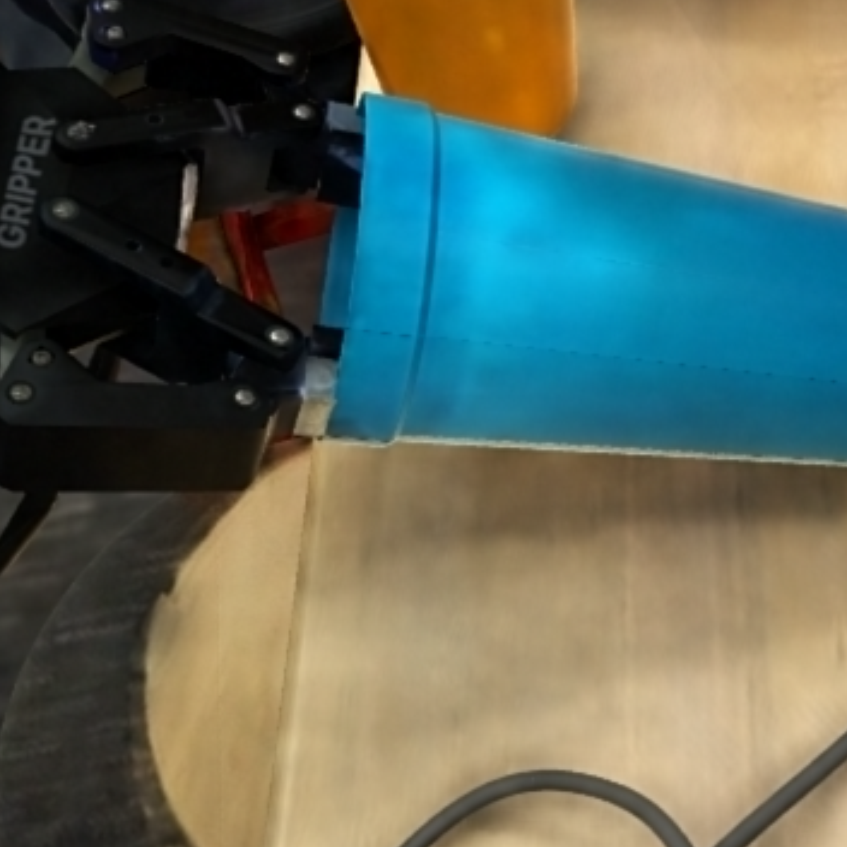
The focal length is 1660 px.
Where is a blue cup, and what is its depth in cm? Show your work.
Location: (499, 316)
Edge pixels: (632, 454), (668, 166)
Apparent span = sqrt((668 - 632)**2 + (454 - 166)**2) = 290 px
True span ~ 7.1 cm
Depth = focal length * true span / apparent span = 1660 * 7.1 / 290 = 40.6 cm
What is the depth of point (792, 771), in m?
0.407
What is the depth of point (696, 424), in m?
0.392
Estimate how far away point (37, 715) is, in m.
0.673
